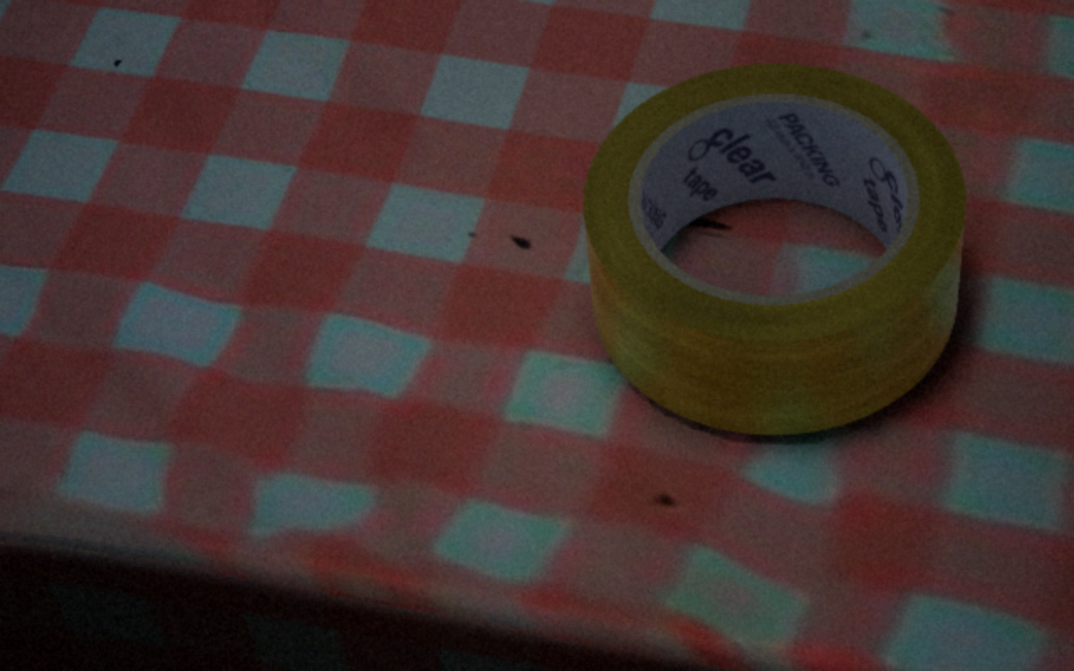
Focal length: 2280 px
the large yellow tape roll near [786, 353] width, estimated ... 10.5 cm
